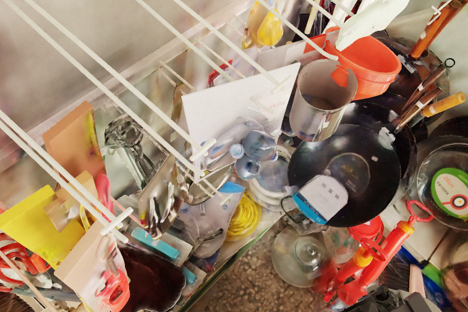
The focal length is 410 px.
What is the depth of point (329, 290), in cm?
141.4
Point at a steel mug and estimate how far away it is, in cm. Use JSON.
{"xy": [317, 81], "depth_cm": 57.0}
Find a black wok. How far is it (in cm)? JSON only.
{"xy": [370, 166], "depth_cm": 130.5}
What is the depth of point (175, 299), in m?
1.036
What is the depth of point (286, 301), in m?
1.432
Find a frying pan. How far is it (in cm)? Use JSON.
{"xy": [453, 181], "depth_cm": 125.1}
